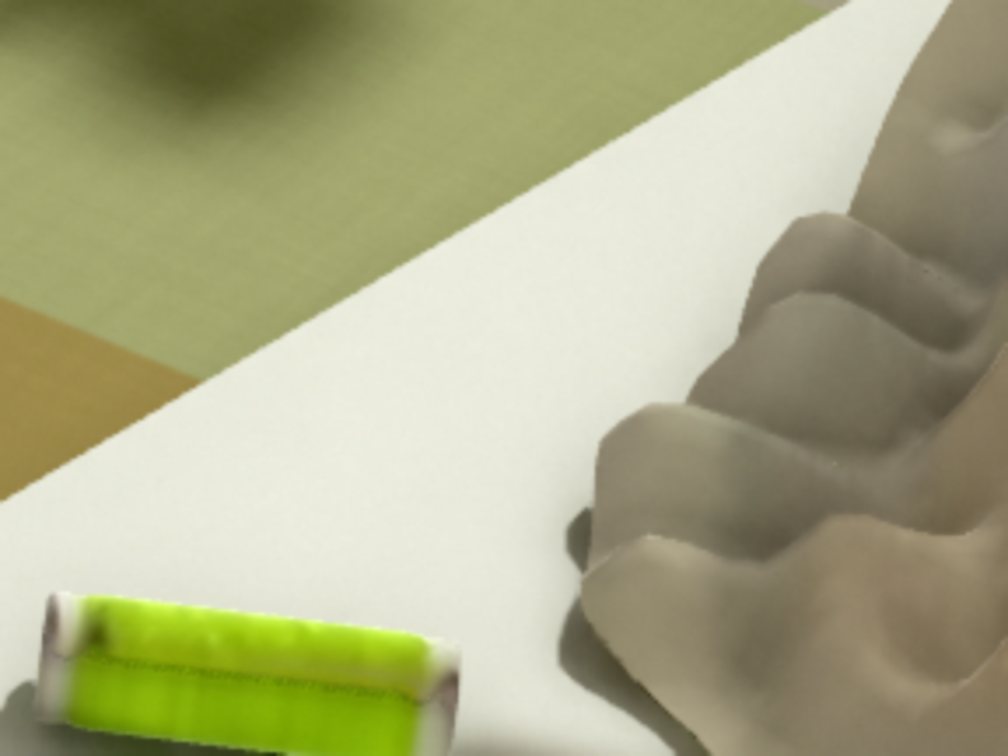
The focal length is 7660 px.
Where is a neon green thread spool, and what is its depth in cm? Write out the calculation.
Pixel: (169, 652)
Edges: (39, 655), (457, 706)
Apparent size = sqrt((457 - 39)^2 + (706 - 655)^2) = 421 px
Actual size: about 6.5 cm
Depth = focal length * actual size / apparent size = 7660 * 6.5 / 421 = 118.3 cm
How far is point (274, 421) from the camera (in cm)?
127.7
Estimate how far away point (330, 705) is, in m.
1.189
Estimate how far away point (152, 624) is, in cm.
119.3
